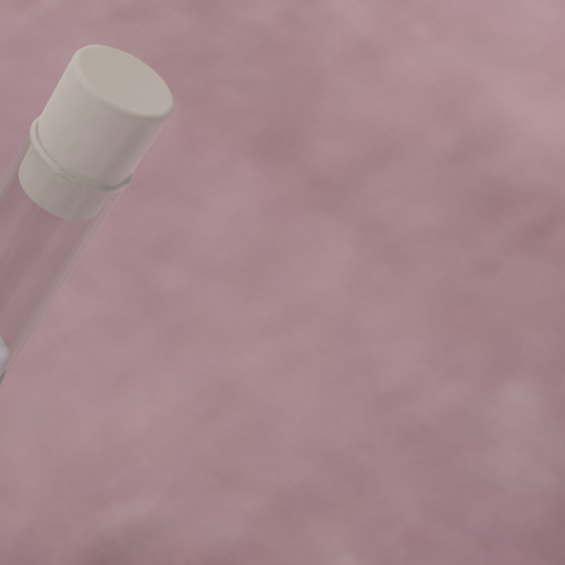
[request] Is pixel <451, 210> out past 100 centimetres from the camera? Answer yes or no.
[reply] no
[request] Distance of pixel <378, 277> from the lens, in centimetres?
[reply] 55.2
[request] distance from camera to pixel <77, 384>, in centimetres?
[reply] 53.3
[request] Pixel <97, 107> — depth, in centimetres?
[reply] 34.2
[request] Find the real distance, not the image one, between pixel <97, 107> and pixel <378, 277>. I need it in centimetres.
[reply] 21.9
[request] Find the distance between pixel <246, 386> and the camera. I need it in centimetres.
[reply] 53.0
